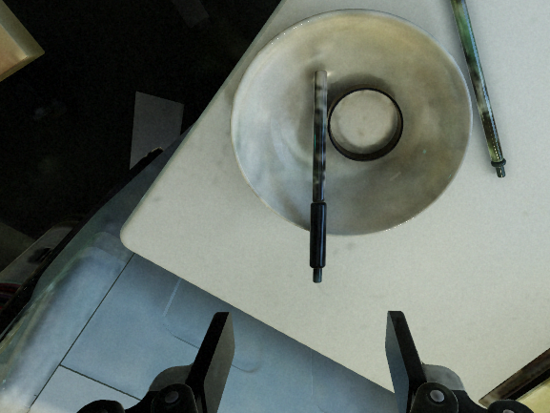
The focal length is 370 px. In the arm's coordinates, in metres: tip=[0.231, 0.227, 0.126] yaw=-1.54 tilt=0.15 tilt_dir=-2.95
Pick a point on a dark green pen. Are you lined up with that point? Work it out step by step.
Dark green pen: pixel (457, 0)
Spot straight below the gripper: (308, 198)
Error right in the picture ≈ 0.090 m
Error up in the picture ≈ 0.126 m
Picture right, in the arm's axes = (cos(yaw), sin(yaw)) = (cos(-1.54), sin(-1.54)) = (0.031, -1.000)
Picture up, in the arm's axes = (-sin(yaw), cos(yaw)) = (1.000, 0.031)
Move = error right × picture right + error up × picture up = 0.090 × (0.031, -1.000) + 0.126 × (1.000, 0.031) = (0.129, -0.086) m
New position = tip + move = (0.231, 0.227) + (0.129, -0.086) = (0.360, 0.141) m
Length of the move = √(0.129² + (-0.086)²) = 0.155 m
Lined up (within 0.02 m)? 0.155 ≥ 0.02, so no
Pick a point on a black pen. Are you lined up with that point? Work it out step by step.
Black pen: pixel (318, 101)
Spot straight below the gripper: (308, 198)
Error right in the picture ≈ 0.007 m
Error up in the picture ≈ 0.069 m
Picture right, in the arm's axes = (cos(yaw), sin(yaw)) = (cos(-1.54), sin(-1.54)) = (0.031, -1.000)
Picture up, in the arm's axes = (-sin(yaw), cos(yaw)) = (1.000, 0.031)
Move = error right × picture right + error up × picture up = 0.007 × (0.031, -1.000) + 0.069 × (1.000, 0.031) = (0.069, -0.005) m
New position = tip + move = (0.231, 0.227) + (0.069, -0.005) = (0.300, 0.222) m
Length of the move = √(0.069² + (-0.005)²) = 0.069 m
Lined up (within 0.02 m)? 0.069 ≥ 0.02, so no
